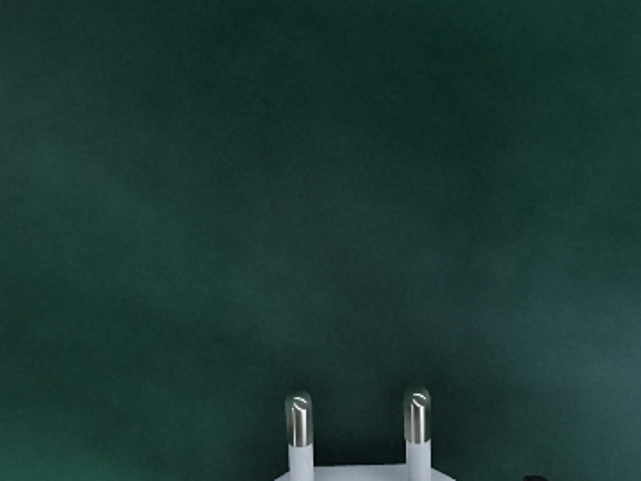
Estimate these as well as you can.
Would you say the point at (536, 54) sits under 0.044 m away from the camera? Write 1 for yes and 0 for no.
0
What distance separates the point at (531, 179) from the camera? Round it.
around 0.08 m
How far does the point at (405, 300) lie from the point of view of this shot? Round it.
around 0.10 m
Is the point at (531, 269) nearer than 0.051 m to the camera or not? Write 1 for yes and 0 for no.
0
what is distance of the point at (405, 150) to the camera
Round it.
around 0.08 m
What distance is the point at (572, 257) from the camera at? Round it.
around 0.09 m
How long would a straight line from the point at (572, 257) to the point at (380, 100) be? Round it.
around 0.03 m
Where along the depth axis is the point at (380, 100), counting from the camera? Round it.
around 0.08 m
